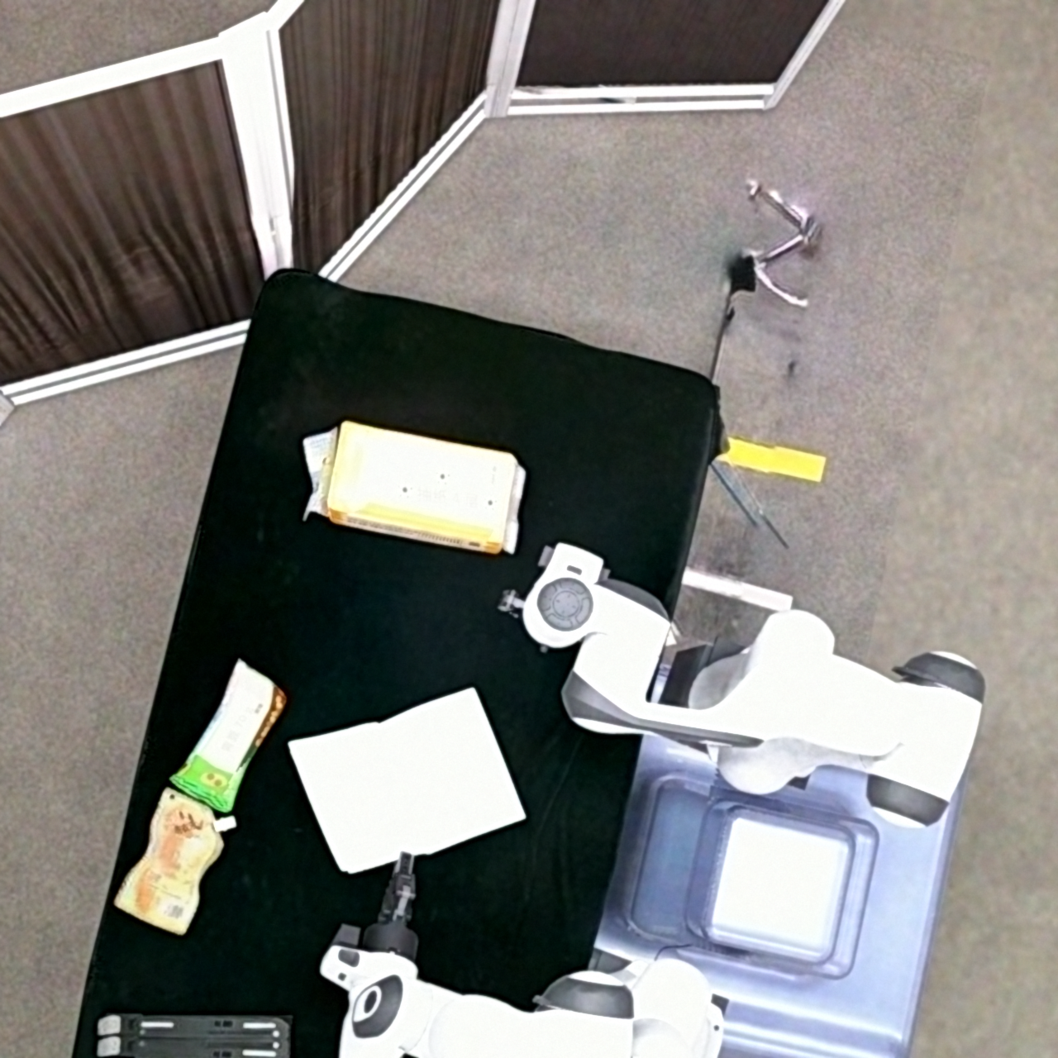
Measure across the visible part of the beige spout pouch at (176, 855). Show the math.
True span ≈ 18.9 cm
Endpoints: (147, 921), (201, 802)
Span in pixels = sqrt((201 - 147)^2 + (921 - 802)^2) = 131 px
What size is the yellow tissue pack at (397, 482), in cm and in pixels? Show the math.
True span ≈ 31.9 cm
Endpoints: (308, 467), (519, 504)
Span in pixels = sqrt((519 - 308)^2 + (504 - 467)^2) = 214 px
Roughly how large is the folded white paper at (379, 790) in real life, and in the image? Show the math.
True span ≈ 29.3 cm
Endpoints: (316, 814), (497, 746)
Span in pixels = sqrt((497 - 316)^2 + (814 - 746)^2) = 193 px
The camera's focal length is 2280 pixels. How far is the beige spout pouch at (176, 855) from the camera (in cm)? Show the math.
Distance from the camera = focal length * true span / span in pixels = 2280 * 18.9 / 131 = 328.9 cm
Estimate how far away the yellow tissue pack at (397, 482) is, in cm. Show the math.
Distance from the camera = focal length * true span / span in pixels = 2280 * 31.9 / 214 = 339.9 cm
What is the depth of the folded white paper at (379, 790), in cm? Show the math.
Distance from the camera = focal length * true span / span in pixels = 2280 * 29.3 / 193 = 346.1 cm
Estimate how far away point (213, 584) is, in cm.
340.4
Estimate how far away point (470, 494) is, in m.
3.379
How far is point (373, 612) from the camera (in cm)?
341.7
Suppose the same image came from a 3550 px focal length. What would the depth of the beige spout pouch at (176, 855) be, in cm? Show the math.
Distance from the camera = focal length * true span / span in pixels = 3550 * 18.9 / 131 = 512.2 cm
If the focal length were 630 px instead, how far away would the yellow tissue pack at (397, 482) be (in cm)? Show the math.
Distance from the camera = focal length * true span / span in pixels = 630 * 31.9 / 214 = 93.9 cm
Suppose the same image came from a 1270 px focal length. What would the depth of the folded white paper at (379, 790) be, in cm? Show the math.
Distance from the camera = focal length * true span / span in pixels = 1270 * 29.3 / 193 = 192.8 cm
